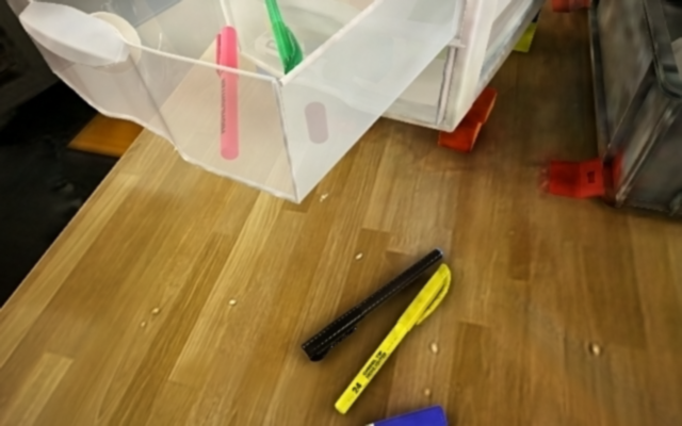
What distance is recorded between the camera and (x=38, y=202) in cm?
145.7

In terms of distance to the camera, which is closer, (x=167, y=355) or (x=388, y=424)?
(x=388, y=424)

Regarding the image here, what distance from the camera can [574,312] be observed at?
12.39 inches

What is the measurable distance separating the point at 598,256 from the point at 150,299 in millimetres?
376

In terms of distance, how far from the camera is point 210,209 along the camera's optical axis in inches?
15.82

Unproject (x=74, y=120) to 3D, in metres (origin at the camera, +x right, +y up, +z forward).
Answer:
(-1.114, 0.385, 1.721)

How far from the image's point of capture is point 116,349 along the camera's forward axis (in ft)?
1.06

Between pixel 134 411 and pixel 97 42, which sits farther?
pixel 134 411

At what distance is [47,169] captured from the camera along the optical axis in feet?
5.10

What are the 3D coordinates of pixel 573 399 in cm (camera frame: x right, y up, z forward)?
(15.8, -12.7, 27.9)

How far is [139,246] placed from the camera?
382mm

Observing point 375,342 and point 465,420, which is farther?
point 375,342

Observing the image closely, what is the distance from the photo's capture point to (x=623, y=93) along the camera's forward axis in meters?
0.38

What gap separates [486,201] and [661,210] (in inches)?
5.54

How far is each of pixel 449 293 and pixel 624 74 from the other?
0.27m

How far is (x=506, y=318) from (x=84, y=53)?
31.6 centimetres

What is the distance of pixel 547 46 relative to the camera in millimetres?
520

